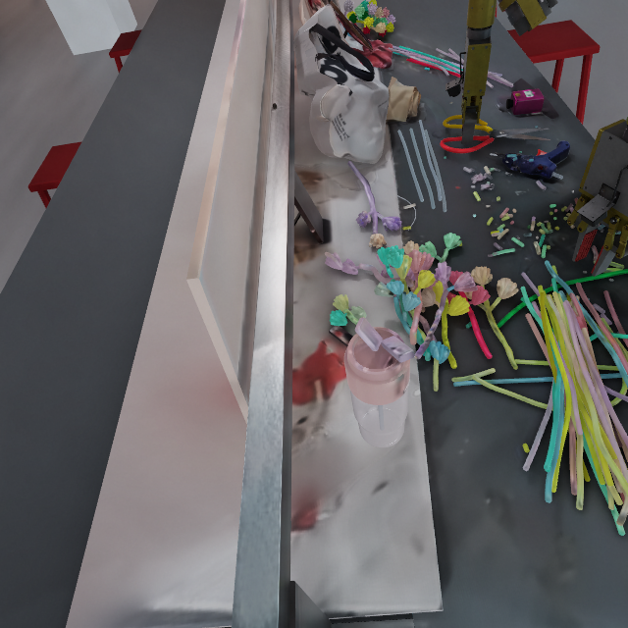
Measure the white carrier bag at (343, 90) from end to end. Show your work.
True span: about 34.6 cm
Endpoints: (321, 7), (363, 162)
Apparent span = sqrt((363 - 321)^2 + (162 - 7)^2) = 161 px
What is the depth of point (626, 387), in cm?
61.8
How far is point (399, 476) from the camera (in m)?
0.592
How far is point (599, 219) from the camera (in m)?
0.617
